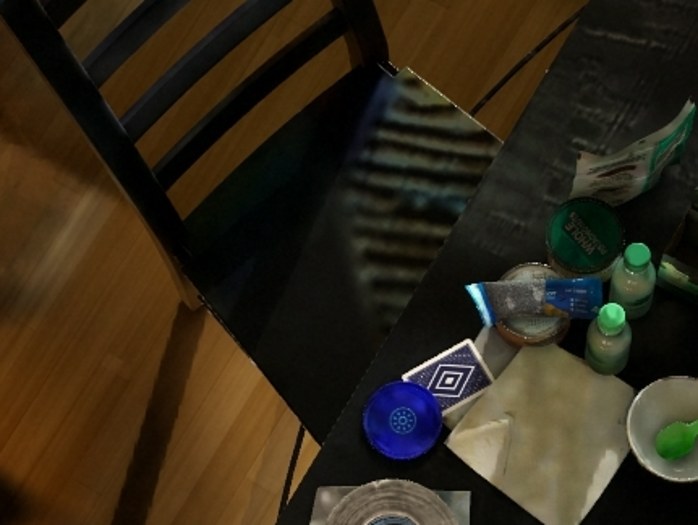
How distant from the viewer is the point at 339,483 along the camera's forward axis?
2087 mm

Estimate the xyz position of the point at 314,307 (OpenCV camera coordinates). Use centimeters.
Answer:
(-4.4, 5.8, 245.7)

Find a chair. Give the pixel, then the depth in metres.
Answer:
(306, 214), 2.497 metres

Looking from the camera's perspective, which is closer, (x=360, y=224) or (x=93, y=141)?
(x=93, y=141)

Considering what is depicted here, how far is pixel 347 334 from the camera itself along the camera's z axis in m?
2.44

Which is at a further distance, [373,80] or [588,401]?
[373,80]

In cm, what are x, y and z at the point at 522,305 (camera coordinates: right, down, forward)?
(18.7, 4.6, 205.2)

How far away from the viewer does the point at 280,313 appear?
2.46m

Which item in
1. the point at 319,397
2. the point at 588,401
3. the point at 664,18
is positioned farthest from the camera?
the point at 319,397

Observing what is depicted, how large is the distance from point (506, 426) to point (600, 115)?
0.39m

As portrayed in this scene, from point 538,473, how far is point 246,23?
67.1 cm

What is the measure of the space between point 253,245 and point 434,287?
41.4cm

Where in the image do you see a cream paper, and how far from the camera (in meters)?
[569,430], 2.070 meters

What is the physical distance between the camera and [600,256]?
2072 mm

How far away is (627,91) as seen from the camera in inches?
86.55

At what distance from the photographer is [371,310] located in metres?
2.45

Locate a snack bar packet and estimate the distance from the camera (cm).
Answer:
(541, 303), 205.2 cm

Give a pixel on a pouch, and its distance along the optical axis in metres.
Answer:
(604, 175), 2.034 metres

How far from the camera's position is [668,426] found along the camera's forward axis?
2045 millimetres

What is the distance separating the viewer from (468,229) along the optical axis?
7.101 ft

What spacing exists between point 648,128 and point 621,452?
382 mm
